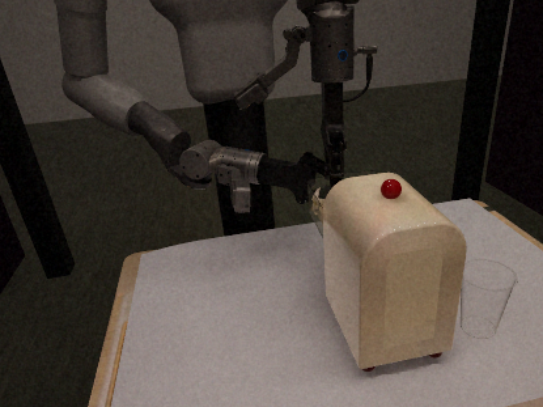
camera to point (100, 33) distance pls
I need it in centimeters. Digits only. 85.8
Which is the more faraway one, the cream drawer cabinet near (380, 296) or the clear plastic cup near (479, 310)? clear plastic cup
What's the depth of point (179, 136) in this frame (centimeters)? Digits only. 82.0
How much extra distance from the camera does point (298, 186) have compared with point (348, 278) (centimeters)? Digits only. 25.1
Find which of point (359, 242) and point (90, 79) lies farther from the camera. point (90, 79)
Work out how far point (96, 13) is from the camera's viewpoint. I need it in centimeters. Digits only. 83.3
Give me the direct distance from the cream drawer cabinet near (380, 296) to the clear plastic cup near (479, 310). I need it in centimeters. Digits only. 17.3
